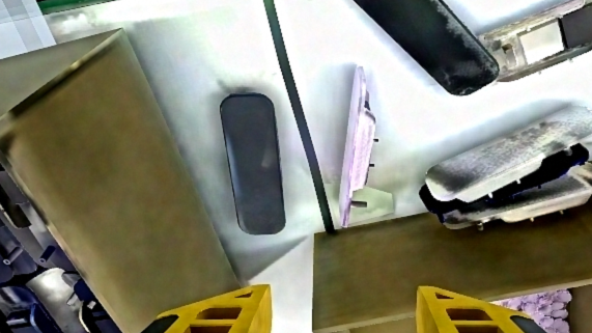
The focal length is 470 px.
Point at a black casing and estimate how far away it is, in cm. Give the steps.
Position in the image: (461, 62)
Endpoints: (398, 43), (442, 0)
Size in pixels = √((442 − 398)² + (43 − 0)²) = 62 px
True size ≈ 3.1 cm
Depth = focal length × true size / size in pixels = 470 × 3.1 / 62 = 23.5 cm
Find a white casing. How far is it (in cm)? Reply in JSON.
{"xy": [498, 165], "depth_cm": 26.9}
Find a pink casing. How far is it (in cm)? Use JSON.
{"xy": [361, 133], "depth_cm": 25.1}
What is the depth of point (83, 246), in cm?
19.6
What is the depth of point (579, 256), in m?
0.26
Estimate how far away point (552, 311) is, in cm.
35.2
